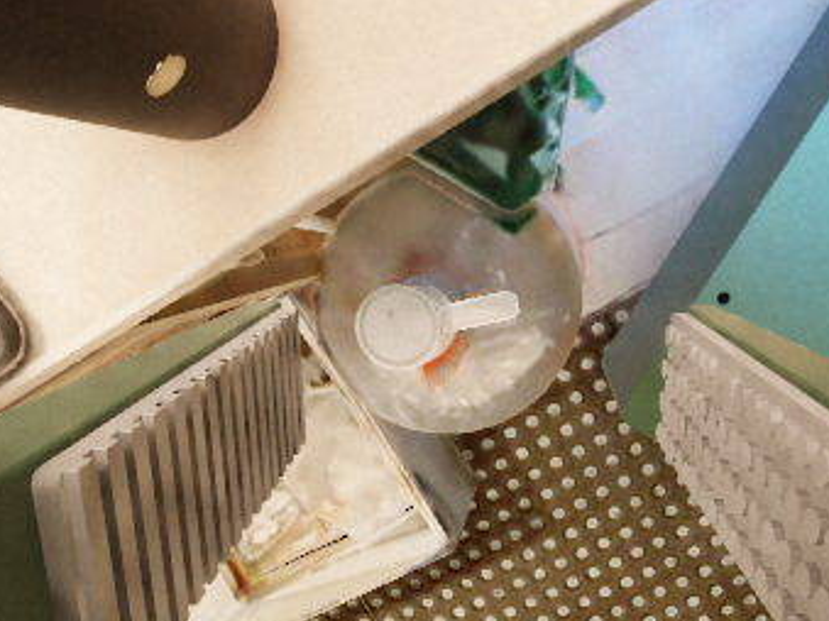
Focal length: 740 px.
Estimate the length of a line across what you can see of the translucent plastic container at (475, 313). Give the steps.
Physical size ≈ 24.6 cm
Edge pixels: (323, 270), (574, 341)
Size in the image = √((574 - 323)² + (341 - 270)²) = 261 px
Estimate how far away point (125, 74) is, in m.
0.138
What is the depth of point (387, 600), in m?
1.155
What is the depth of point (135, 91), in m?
0.146
